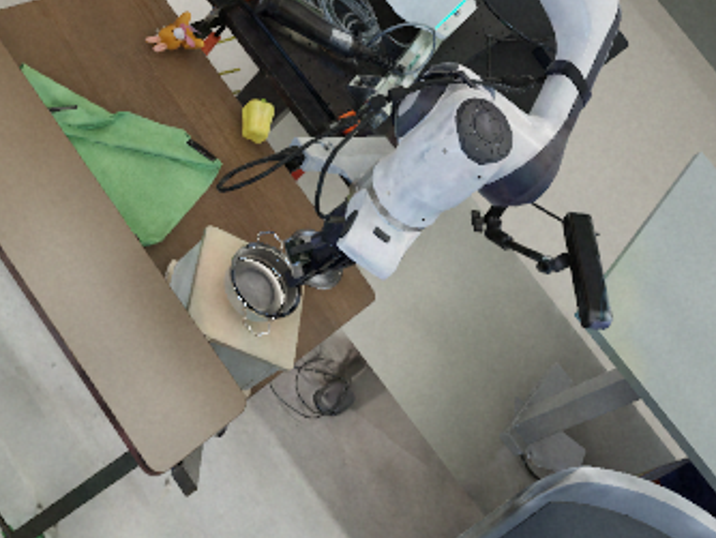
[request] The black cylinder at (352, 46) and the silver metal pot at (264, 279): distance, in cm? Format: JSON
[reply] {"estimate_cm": 51.7}
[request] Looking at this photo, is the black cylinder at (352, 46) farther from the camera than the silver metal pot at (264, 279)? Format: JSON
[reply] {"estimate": true}
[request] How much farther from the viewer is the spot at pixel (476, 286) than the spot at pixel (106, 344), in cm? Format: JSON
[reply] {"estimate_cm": 172.3}
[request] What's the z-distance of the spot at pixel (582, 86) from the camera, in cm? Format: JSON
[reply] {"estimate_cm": 103.5}
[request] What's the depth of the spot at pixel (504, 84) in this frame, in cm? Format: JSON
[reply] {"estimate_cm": 105.3}
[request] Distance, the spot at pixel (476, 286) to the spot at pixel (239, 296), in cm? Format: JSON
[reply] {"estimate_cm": 168.9}
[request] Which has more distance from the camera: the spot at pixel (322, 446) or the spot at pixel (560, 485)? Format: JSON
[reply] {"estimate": "spot at pixel (322, 446)"}
